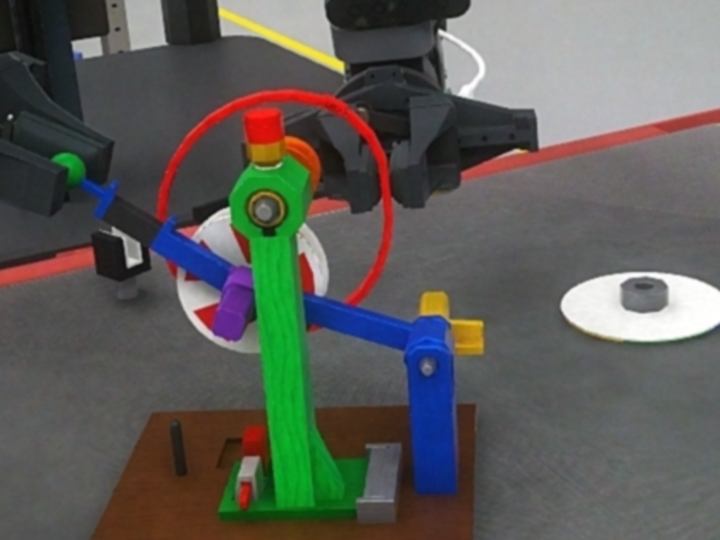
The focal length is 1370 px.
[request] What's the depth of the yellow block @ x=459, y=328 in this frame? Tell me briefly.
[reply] Around 667 mm.
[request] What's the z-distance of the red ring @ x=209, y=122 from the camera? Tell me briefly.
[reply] I'd say 678 mm.
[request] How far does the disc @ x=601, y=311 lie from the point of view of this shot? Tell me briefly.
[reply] Maybe 853 mm.
